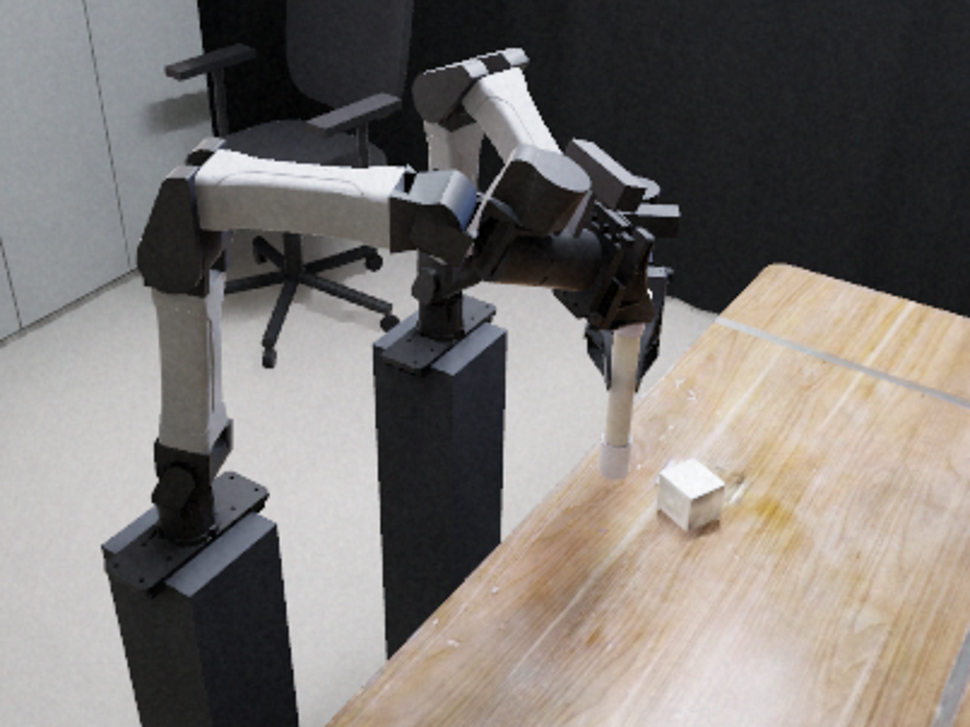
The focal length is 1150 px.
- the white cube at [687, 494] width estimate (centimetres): 8
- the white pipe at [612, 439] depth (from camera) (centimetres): 120
